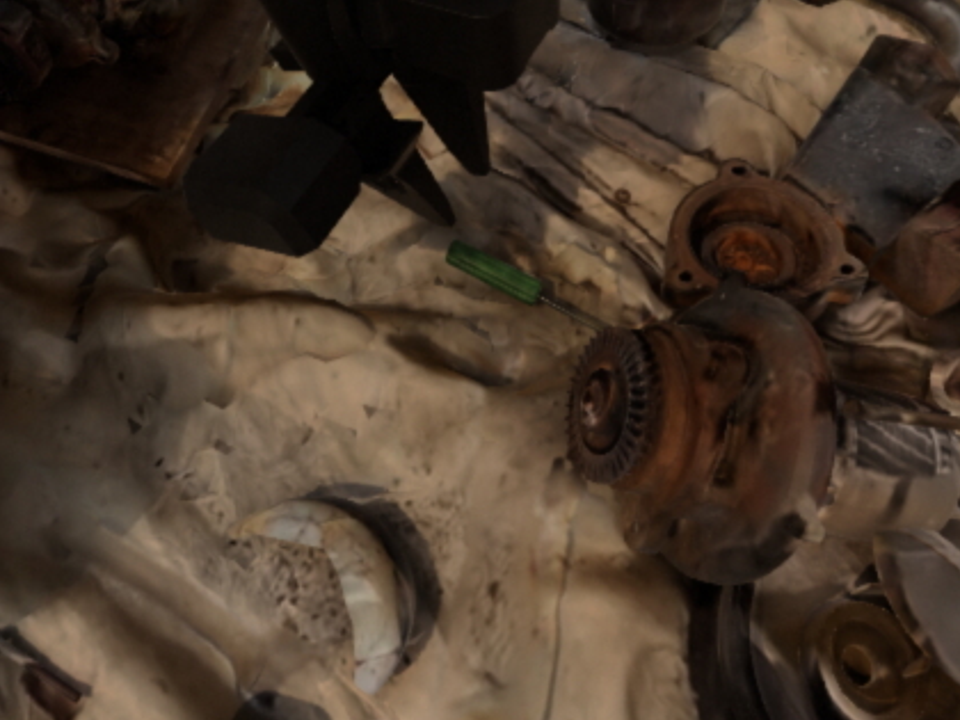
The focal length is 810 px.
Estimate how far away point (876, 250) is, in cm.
39.6
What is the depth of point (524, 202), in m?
0.438
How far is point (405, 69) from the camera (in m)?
0.353
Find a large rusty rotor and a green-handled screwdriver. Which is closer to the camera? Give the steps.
Large rusty rotor: at (686, 430), depth ≈ 29.6 cm
Green-handled screwdriver: at (504, 282), depth ≈ 40.6 cm
Depths: 29.6 < 40.6
Closer to the camera: large rusty rotor
